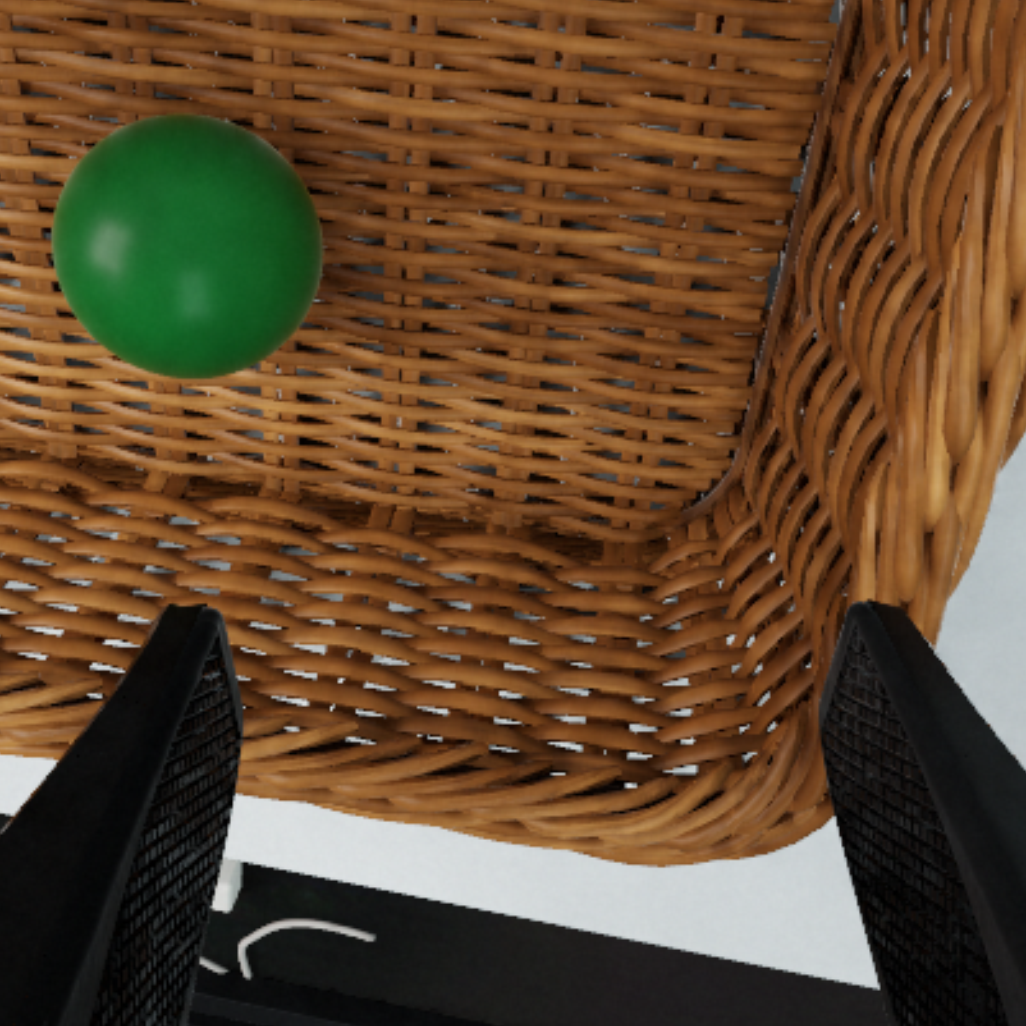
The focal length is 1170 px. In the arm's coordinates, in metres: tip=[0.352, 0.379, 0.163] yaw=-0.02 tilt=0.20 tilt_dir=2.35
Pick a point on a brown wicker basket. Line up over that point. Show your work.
Brown wicker basket: pixel (904, 428)
Going straight down, the gripper lands at: (604, 284)
Gap right in the picture: about 0.044 m
Gap up in the picture: about 0.007 m, after correcting for the viewing angle (in raw pixels, the point is below the landing spot)
Picture right, in the arm's axes = (cos(yaw), sin(yaw)) = (cos(-0.02), sin(-0.02)) = (1.000, -0.020)
Picture up, in the arm's axes = (-sin(yaw), cos(yaw)) = (0.020, 1.000)
Move = gap right * picture right + gap up * picture up = 0.044 * (1.000, -0.020) + 0.007 * (0.020, 1.000) = (0.044, 0.006) m
Goal = tip + move = (0.352, 0.379) + (0.044, 0.006) = (0.396, 0.385) m
Length of the move = sqrt(0.044^2 + 0.006^2) = 0.044 m
Lined up already (within 0.02 m)? 0.044 >= 0.02, so no
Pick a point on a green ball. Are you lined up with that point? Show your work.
Green ball: pixel (205, 211)
Going straight down, the gripper lands at: (604, 284)
Gap right in the picture: about -0.057 m
Gap up in the picture: about 0.024 m
Picture right, in the arm's axes = (cos(yaw), sin(yaw)) = (cos(-0.02), sin(-0.02)) = (1.000, -0.020)
Picture up, in the arm's axes = (-sin(yaw), cos(yaw)) = (0.020, 1.000)
Move = gap right * picture right + gap up * picture up = -0.057 * (1.000, -0.020) + 0.024 * (0.020, 1.000) = (-0.057, 0.025) m
Goal = tip + move = (0.352, 0.379) + (-0.057, 0.025) = (0.295, 0.404) m
Length of the move = sqrt((-0.057)^2 + 0.025^2) = 0.062 m
Lined up (within 0.02 m)? 0.062 >= 0.02, so no
